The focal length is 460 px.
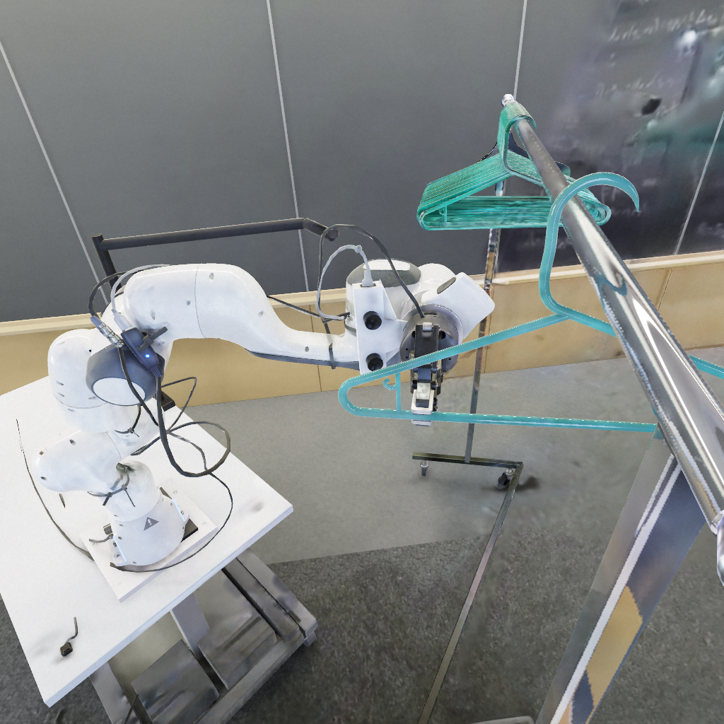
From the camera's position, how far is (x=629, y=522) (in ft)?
0.763

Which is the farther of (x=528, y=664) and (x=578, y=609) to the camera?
(x=578, y=609)

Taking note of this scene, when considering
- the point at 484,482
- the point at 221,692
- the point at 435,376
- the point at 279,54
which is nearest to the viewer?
the point at 435,376

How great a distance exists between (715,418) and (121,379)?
0.667 metres

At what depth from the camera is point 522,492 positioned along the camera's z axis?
2.121 m

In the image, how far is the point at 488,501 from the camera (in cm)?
208.9

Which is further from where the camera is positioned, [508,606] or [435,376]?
[508,606]

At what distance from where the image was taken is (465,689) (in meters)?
1.486

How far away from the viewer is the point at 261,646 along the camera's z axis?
1.442 m

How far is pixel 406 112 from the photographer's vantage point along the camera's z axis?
80.42 inches

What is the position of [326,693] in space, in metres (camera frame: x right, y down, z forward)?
(-0.117, 1.090, 1.499)

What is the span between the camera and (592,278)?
1.071 ft

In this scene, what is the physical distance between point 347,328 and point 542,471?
6.077ft

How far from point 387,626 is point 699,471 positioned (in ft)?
5.746

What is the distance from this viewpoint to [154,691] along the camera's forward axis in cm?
135.4

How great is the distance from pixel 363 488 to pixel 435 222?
1.458 m

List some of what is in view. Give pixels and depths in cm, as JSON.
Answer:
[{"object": "clothes rack", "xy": [654, 515], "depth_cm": 21.1}, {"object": "green coat hanger", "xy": [594, 179], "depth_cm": 32.3}]

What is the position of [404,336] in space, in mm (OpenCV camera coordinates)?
(53, -32, 569)
